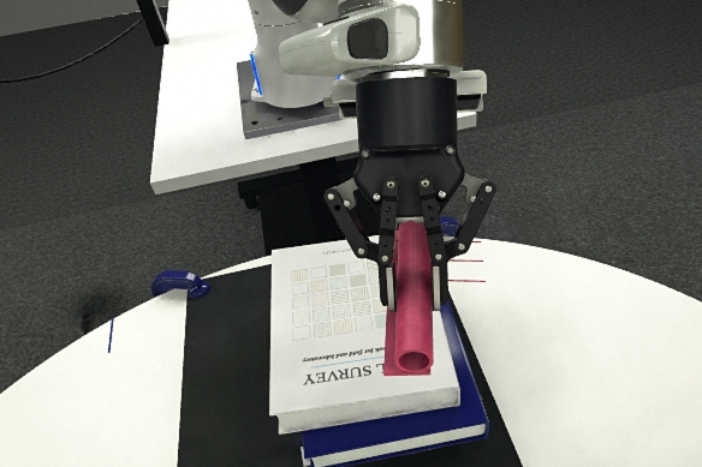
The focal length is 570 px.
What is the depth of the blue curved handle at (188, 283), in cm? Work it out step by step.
Physical size ≈ 8.2 cm
Edges: (151, 283), (208, 283)
Apparent size = 208 − 151 = 57 px
Distance = focal length × physical size / apparent size = 570 × 8.2 / 57 = 82.0 cm
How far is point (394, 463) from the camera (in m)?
0.616
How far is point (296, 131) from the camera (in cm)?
105.8
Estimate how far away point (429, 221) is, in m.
0.427
